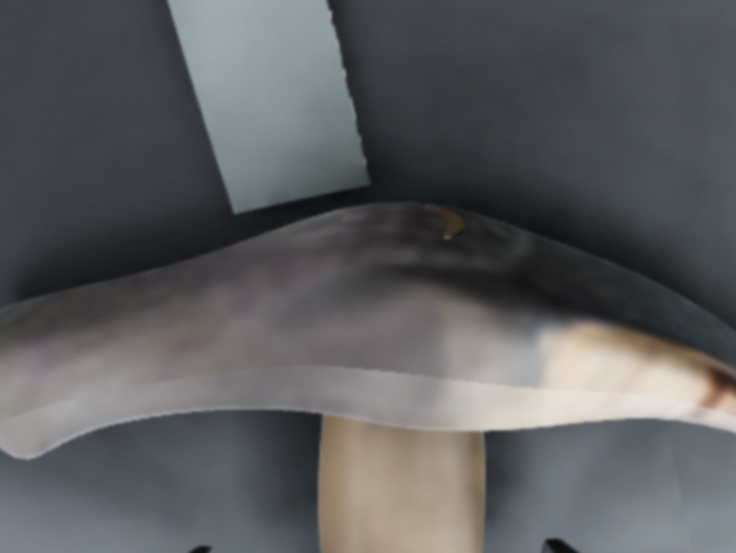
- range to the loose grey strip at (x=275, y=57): 75 millimetres
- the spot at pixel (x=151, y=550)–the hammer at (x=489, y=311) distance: 94 millimetres
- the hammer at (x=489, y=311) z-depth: 67 millimetres
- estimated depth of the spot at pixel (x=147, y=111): 80 millimetres
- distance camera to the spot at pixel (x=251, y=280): 71 millimetres
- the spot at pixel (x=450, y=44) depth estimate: 77 millimetres
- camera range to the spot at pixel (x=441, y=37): 76 millimetres
